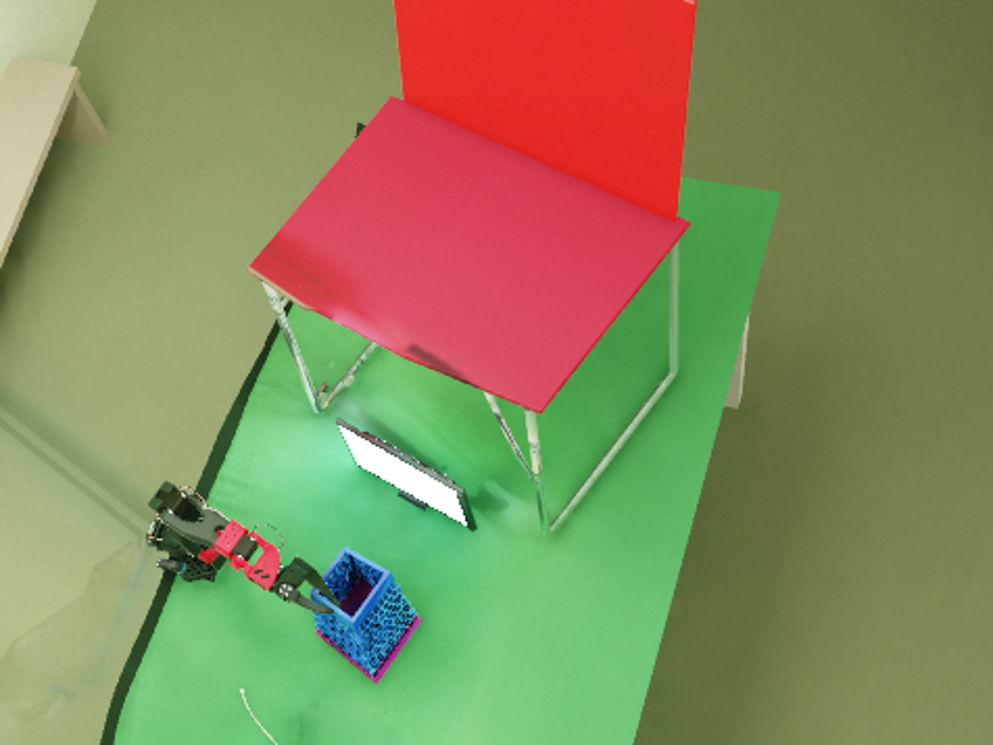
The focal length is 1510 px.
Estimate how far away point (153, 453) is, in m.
3.550
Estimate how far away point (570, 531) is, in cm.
248.6
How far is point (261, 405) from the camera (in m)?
2.683
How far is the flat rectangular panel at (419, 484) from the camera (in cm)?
253.4
